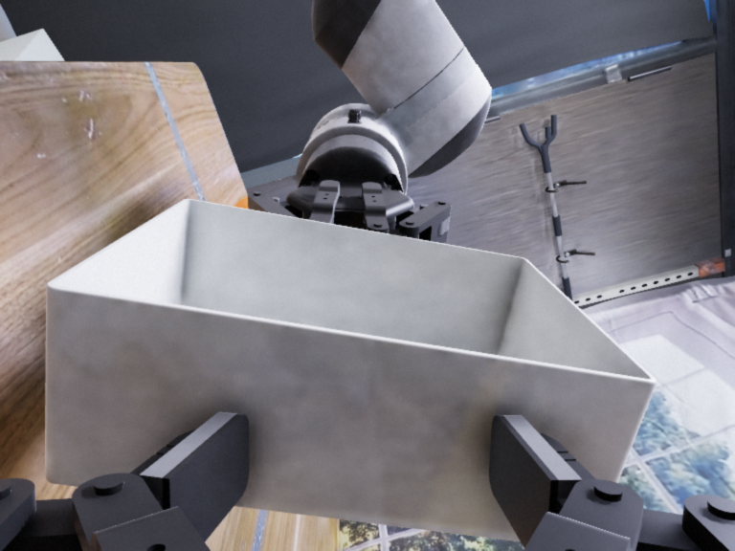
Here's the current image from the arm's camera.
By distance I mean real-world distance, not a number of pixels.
how far between pixel (85, 522) and pixel (316, 395) 6.4cm.
What depth would a depth sensor at the camera report for pixel (77, 236)? 37.5cm.
Please report the distance between the lens and pixel (316, 449). 14.7cm.
